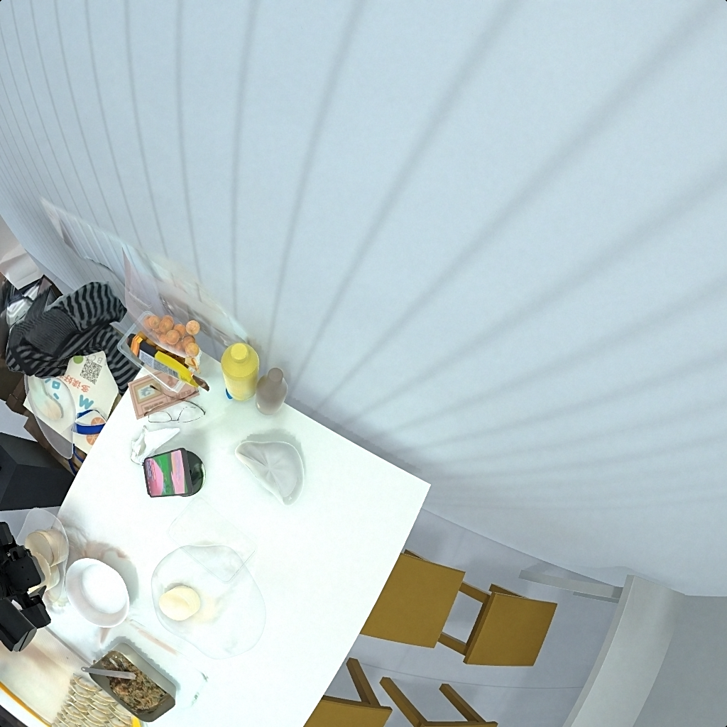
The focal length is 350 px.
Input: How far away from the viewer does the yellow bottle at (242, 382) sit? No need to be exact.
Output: About 0.58 meters.
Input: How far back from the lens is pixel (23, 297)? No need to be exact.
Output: 0.58 meters, roughly.
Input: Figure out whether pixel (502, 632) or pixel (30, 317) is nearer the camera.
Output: It's pixel (30, 317).
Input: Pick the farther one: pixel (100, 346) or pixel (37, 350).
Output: Pixel (100, 346), I'd say.
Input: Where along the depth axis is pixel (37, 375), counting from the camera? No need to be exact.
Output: Looks like 0.62 meters.
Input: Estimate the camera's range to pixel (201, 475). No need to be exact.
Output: Close to 0.64 meters.
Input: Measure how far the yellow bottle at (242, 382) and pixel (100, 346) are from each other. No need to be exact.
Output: It's about 0.47 meters.
